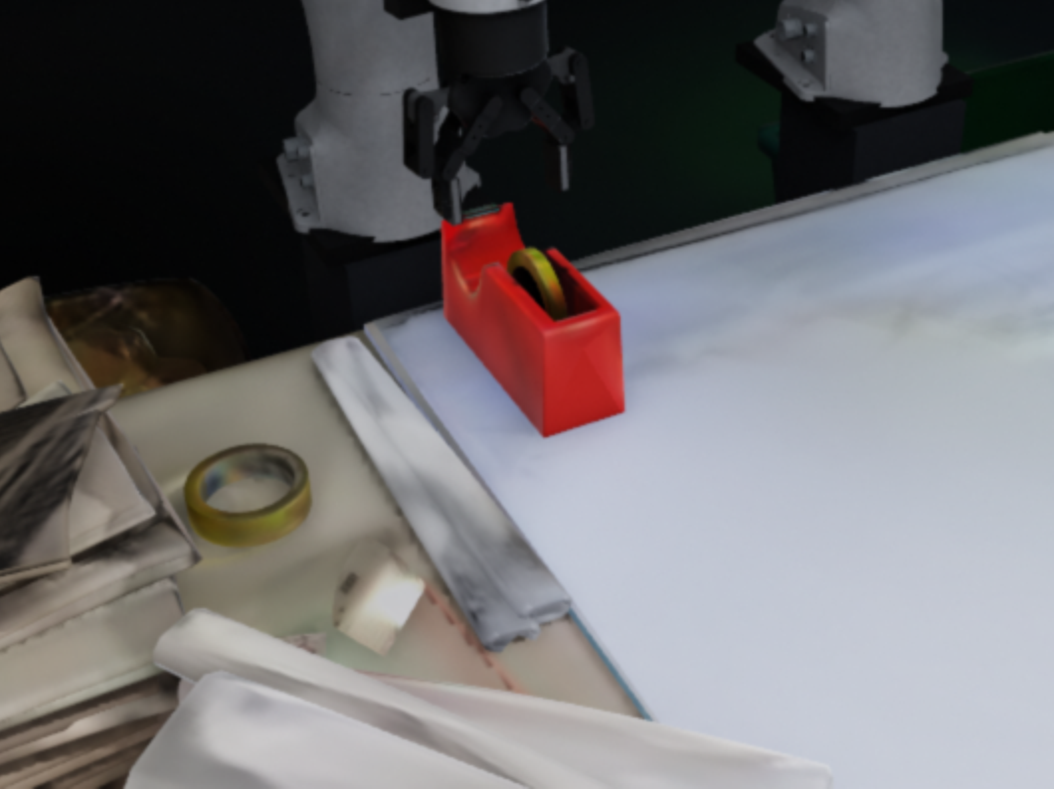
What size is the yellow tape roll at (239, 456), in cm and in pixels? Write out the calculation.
Physical span ≈ 8.8 cm
Edges: (187, 505), (309, 485)
Apparent span = √((309 - 187)² + (505 - 485)²) = 124 px
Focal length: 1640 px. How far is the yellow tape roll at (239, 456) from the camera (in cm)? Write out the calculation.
Depth = focal length · physical span / apparent span = 1640 · 8.8 / 124 = 116.4 cm
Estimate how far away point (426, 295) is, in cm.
155.3
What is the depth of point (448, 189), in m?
1.166
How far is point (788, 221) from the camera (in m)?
1.520
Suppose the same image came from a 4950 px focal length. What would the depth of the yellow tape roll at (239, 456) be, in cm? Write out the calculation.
Depth = focal length · physical span / apparent span = 4950 · 8.8 / 124 = 351.3 cm
